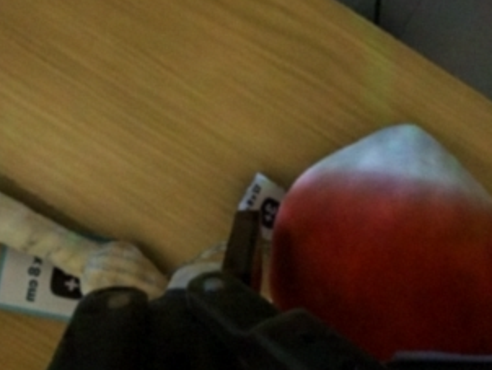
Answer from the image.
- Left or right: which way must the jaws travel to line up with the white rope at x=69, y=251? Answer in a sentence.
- From the hand's current position, the white rope at x=69, y=251 is to the left.
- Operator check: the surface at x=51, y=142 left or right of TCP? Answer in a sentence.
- In this image, the surface at x=51, y=142 sits on the gripper's left.
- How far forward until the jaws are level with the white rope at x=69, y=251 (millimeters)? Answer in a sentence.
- Looking down the gripper's axis, the fingertips are behind the white rope at x=69, y=251 by 9 mm.
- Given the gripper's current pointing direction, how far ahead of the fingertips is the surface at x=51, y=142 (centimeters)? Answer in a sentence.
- In the pointing direction, the distance still to close between the jaws and the surface at x=51, y=142 is 3.3 cm.
